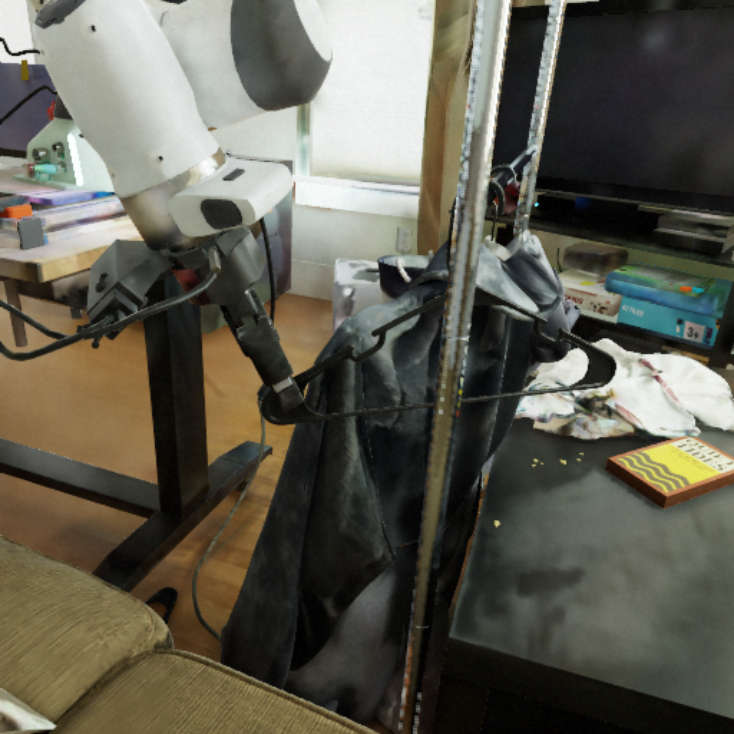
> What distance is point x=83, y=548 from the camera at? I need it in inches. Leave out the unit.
53.3
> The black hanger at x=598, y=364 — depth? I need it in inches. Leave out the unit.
28.4
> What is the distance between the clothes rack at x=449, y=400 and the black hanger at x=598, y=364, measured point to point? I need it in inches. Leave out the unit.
9.2
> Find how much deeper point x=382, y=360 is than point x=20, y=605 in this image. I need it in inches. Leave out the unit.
5.0
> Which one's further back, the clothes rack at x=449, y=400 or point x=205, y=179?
clothes rack at x=449, y=400
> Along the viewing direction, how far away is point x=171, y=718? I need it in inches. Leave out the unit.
20.0
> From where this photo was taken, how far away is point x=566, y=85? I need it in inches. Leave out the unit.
83.6
